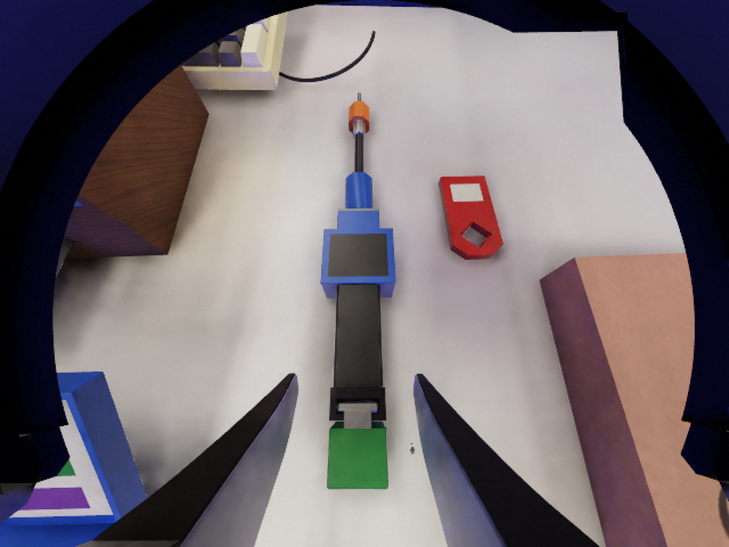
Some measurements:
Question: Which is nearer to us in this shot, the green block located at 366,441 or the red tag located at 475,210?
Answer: the green block

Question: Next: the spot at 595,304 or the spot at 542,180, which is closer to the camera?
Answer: the spot at 595,304

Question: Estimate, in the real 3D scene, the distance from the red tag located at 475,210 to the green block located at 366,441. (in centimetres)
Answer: 16.0 cm

